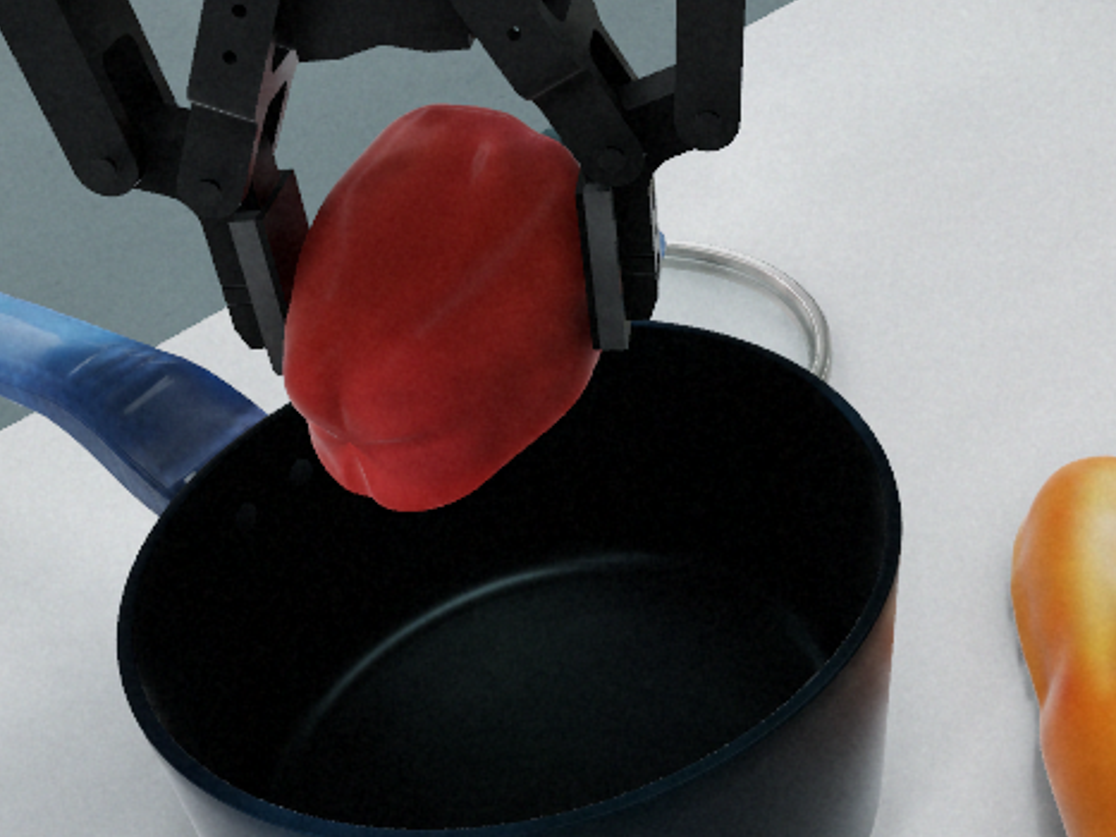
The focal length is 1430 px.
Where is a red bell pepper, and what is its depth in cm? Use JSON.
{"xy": [400, 261], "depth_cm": 26.8}
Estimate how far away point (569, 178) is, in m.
0.28
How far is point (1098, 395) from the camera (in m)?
0.49
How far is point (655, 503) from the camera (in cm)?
41.8
